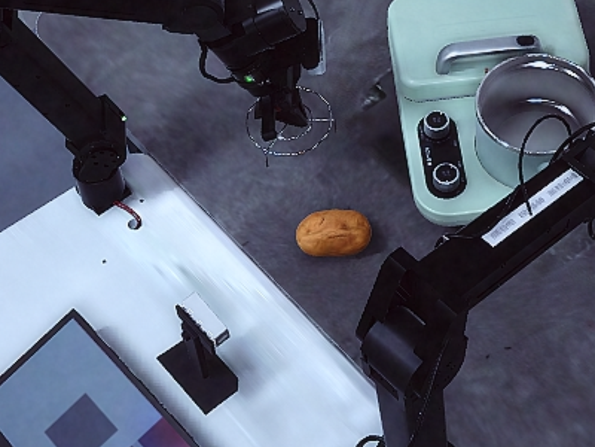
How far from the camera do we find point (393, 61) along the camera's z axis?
1.850 meters

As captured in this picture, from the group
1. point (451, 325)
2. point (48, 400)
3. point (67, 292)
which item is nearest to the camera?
point (451, 325)

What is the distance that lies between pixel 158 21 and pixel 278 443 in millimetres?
509

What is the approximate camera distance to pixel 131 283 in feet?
5.738

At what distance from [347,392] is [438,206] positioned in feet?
0.859

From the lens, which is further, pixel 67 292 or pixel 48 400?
pixel 67 292

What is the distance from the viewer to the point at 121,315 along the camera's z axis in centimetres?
172.3

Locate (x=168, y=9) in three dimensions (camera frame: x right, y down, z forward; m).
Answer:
(-0.144, -0.239, 1.525)

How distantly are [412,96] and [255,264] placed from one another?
305 millimetres

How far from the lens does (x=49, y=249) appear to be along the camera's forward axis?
1786 mm

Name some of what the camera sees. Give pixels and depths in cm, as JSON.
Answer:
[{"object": "display", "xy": [54, 409], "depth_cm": 161.2}, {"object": "brown potato", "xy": [326, 228], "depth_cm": 171.6}]

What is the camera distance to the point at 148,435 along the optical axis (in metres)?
1.572

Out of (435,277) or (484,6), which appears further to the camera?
(484,6)

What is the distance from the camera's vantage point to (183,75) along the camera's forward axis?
1942 mm

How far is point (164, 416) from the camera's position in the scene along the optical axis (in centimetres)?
157.8

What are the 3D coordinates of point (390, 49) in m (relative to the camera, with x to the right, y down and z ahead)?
(0.128, -0.239, 1.872)

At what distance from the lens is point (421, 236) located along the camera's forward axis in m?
1.757

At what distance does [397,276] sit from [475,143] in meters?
0.610
